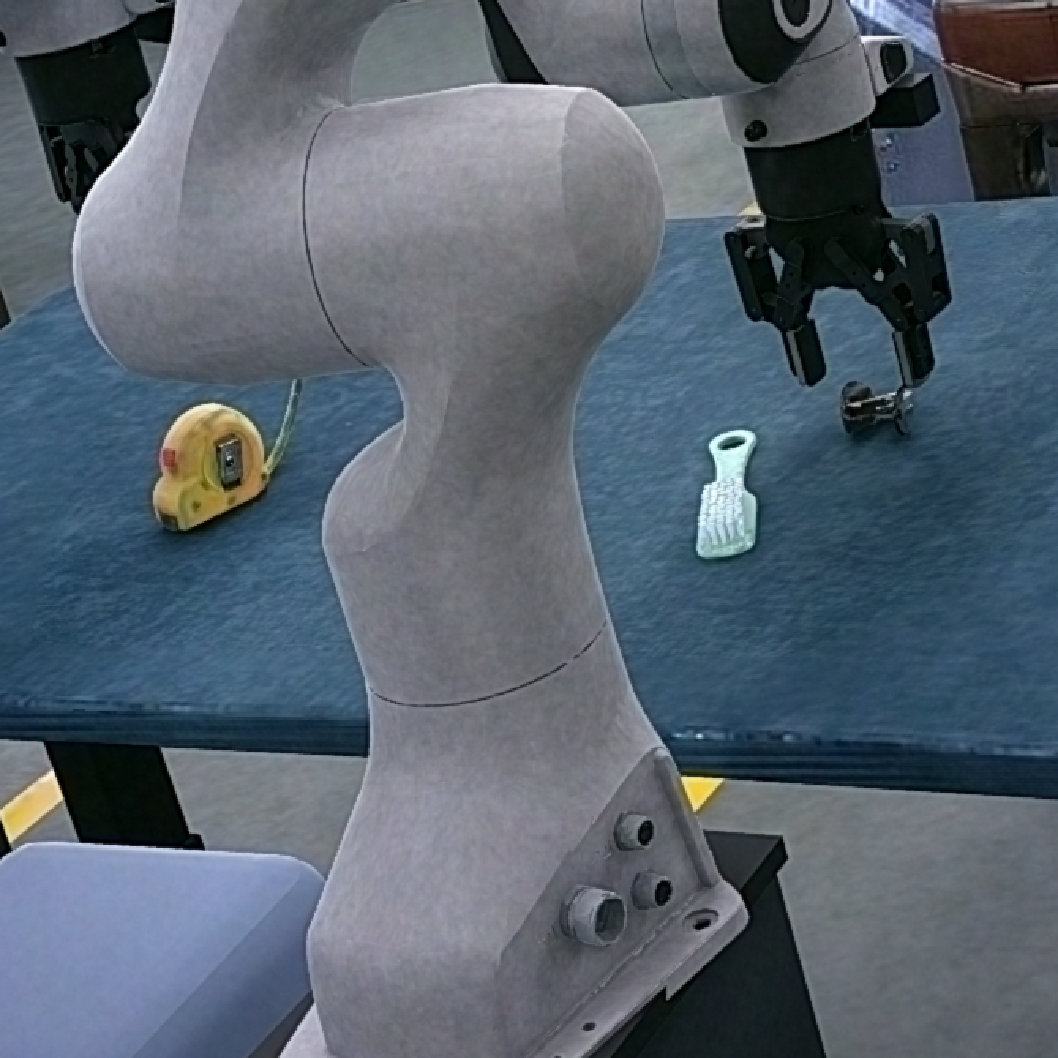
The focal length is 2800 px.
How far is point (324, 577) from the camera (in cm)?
169.7
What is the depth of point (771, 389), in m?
1.808
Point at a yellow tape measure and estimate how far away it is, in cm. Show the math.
Position in the image: (228, 466)
Opposite edges: (208, 404), (253, 497)
Span in pixels = √((253 − 208)² + (497 − 404)²) = 103 px
True span ≈ 6.8 cm
Distance from the camera = focal length × true span / span in pixels = 2800 × 6.8 / 103 = 184.9 cm
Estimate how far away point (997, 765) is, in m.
1.333
